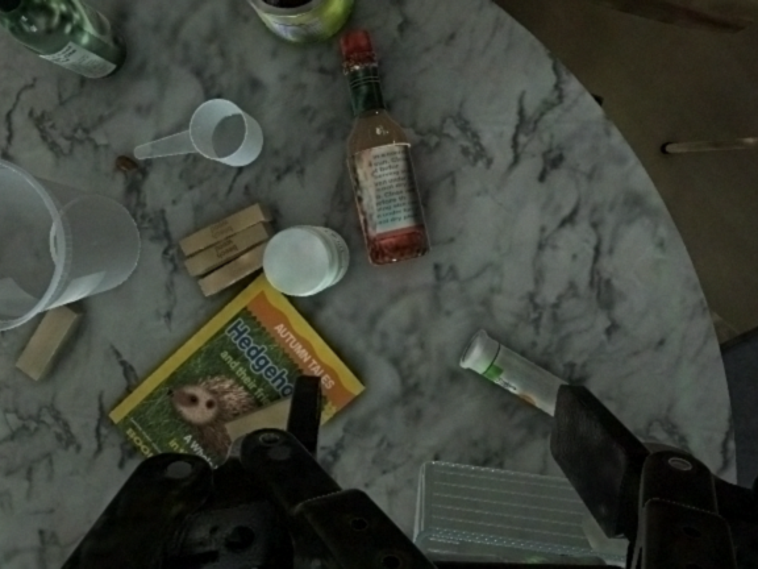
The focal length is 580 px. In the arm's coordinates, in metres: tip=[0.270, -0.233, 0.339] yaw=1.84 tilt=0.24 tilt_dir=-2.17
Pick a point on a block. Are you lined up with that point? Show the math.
Block: pixel (232, 269)
Going straight down, the gripper lands at: (427, 294)
Gap right in the picture: about -0.160 m
Gap up in the picture: about 0.015 m
Picture right, in the arm's axes = (cos(yaw), sin(yaw)) = (cos(1.84), sin(1.84)) = (-0.266, 0.964)
Picture up, in the arm's axes = (-sin(yaw), cos(yaw)) = (-0.964, -0.266)
Move = gap right * picture right + gap up * picture up = -0.160 * (-0.266, 0.964) + 0.015 * (-0.964, -0.266) = (0.028, -0.158) m
Target = tip + move = (0.270, -0.233) + (0.028, -0.158) = (0.298, -0.391) m
Length of the move = sqrt(0.028^2 + (-0.158)^2) = 0.160 m
Lined up (within 0.02 m)? 0.160 >= 0.02, so no
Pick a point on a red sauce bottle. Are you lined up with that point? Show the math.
Red sauce bottle: pixel (390, 145)
Going straight down, the gripper lands at: (427, 294)
Gap right in the picture: about -0.034 m
Gap up in the picture: about 0.115 m
Picture right, in the arm's axes = (cos(yaw), sin(yaw)) = (cos(1.84), sin(1.84)) = (-0.266, 0.964)
Picture up, in the arm's axes = (-sin(yaw), cos(yaw)) = (-0.964, -0.266)
Move = gap right * picture right + gap up * picture up = -0.034 * (-0.266, 0.964) + 0.115 * (-0.964, -0.266) = (-0.102, -0.063) m
Target = tip + move = (0.270, -0.233) + (-0.102, -0.063) = (0.168, -0.296) m
Length of the move = sqrt((-0.102)^2 + (-0.063)^2) = 0.120 m
Lined up (within 0.02 m)? 0.120 >= 0.02, so no
